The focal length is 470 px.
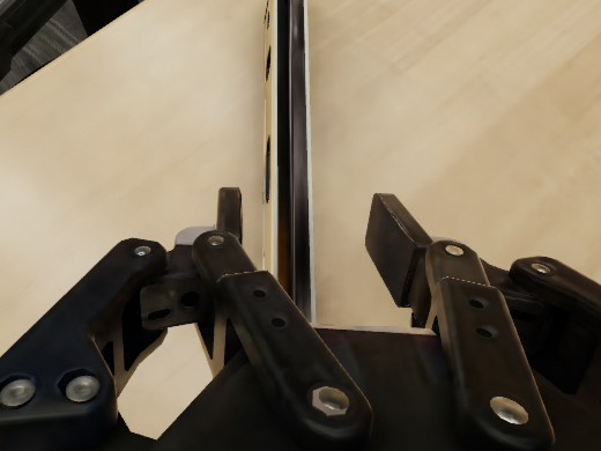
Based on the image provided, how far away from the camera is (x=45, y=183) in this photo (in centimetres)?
21.1

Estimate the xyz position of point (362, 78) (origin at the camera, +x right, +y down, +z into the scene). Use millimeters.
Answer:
(30, -80, 259)

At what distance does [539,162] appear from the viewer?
0.864 feet

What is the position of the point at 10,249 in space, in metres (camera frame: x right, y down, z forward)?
(-0.138, 0.012, 0.200)

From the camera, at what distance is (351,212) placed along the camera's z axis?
23.8 cm

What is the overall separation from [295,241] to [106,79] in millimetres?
139

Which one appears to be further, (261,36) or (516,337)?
(261,36)

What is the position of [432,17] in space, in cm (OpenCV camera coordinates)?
(7.1, -11.8, 27.7)

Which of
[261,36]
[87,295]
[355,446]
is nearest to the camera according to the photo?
[355,446]

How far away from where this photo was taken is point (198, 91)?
239 millimetres

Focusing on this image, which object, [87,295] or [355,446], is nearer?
[355,446]

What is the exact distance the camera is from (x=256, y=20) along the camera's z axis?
25.7 centimetres

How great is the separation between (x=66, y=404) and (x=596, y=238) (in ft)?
0.843

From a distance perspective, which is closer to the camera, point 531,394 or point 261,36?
point 531,394

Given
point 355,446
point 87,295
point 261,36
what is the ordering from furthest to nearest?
point 261,36, point 87,295, point 355,446

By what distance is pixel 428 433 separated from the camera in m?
0.079

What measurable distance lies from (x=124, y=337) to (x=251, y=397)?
5.0 cm

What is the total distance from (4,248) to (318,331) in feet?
0.579

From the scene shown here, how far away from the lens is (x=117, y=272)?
3.96 inches

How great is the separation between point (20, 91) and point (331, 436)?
0.779ft

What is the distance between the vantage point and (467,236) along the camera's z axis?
0.806 ft

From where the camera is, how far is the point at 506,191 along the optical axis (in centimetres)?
25.6

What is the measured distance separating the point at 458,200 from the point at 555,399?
6.55 inches
